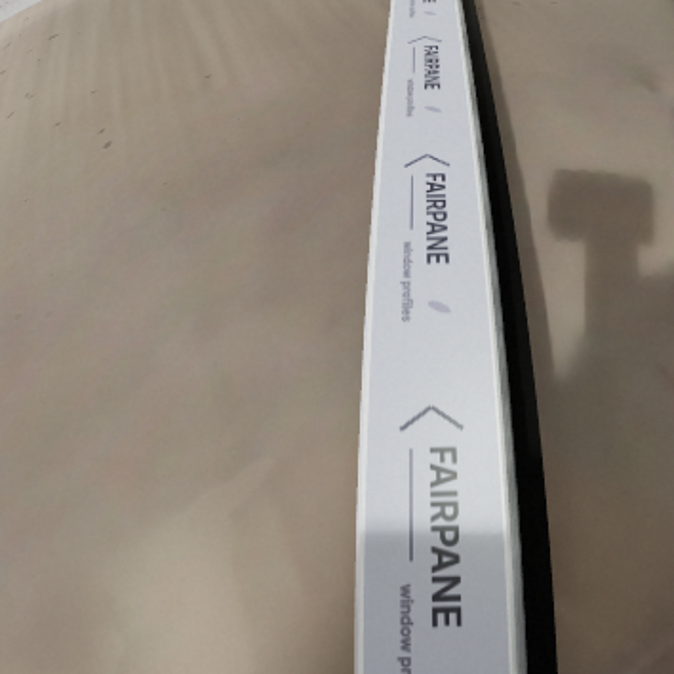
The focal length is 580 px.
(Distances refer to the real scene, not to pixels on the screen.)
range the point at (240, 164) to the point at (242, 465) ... 15.9 cm
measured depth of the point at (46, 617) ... 17.9 cm
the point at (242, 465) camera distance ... 19.8 cm
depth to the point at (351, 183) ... 26.7 cm
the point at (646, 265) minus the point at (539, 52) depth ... -9.8 cm
